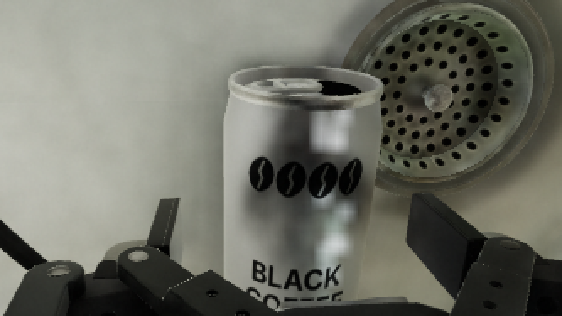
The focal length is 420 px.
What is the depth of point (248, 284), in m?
0.157
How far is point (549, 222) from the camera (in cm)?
21.1
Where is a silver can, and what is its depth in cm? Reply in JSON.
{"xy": [287, 154], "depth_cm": 13.0}
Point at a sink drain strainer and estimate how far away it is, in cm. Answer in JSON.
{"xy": [441, 49], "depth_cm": 19.5}
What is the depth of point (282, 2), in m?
0.168
